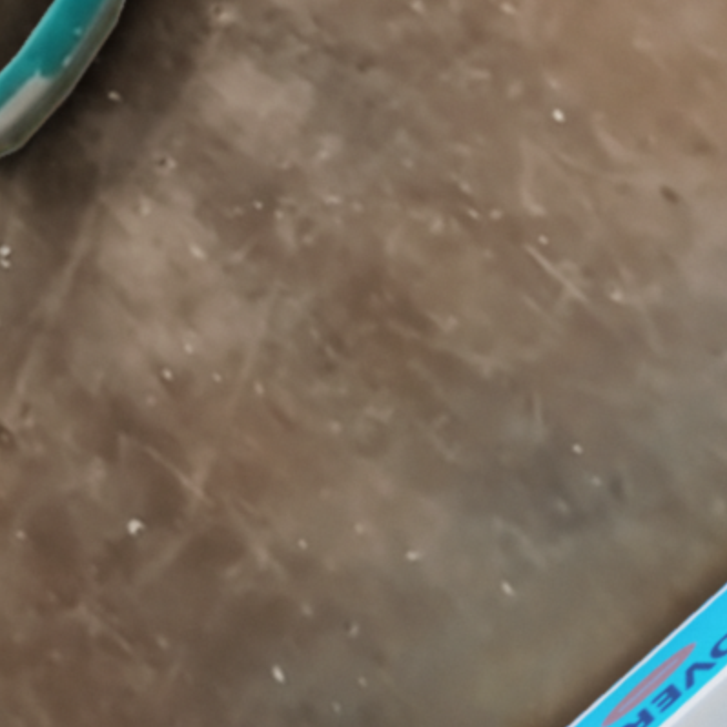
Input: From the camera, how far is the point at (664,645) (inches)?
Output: 15.0 inches.
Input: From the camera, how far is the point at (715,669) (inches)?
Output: 13.5 inches.
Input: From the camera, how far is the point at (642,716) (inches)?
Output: 13.9 inches.
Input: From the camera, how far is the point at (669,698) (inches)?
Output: 13.7 inches.
